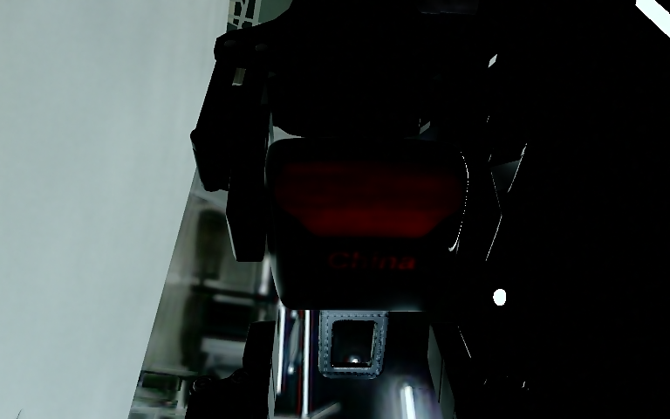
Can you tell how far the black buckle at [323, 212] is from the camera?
roughly 13.2 cm

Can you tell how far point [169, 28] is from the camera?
roughly 83.2 cm

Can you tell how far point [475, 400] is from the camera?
roughly 14.7 cm

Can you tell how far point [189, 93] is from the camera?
roughly 120.0 cm

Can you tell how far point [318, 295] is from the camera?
roughly 14.8 cm

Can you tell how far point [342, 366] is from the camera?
roughly 18.7 cm

